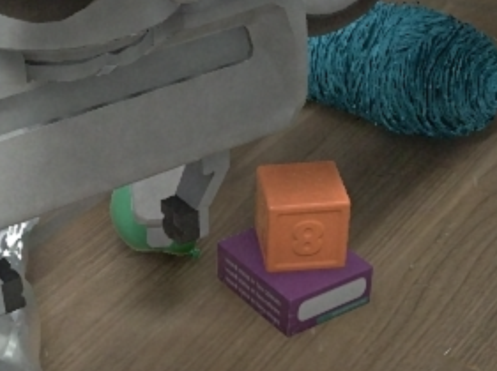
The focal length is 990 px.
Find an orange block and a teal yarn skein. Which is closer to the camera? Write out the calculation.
Orange block: pixel (305, 212), depth ≈ 64.2 cm
Teal yarn skein: pixel (460, 87), depth ≈ 80.6 cm
Compare the depths: 64.2 < 80.6
Closer to the camera: orange block
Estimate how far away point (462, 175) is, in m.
0.811
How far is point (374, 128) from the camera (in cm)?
89.0
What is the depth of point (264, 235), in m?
0.673
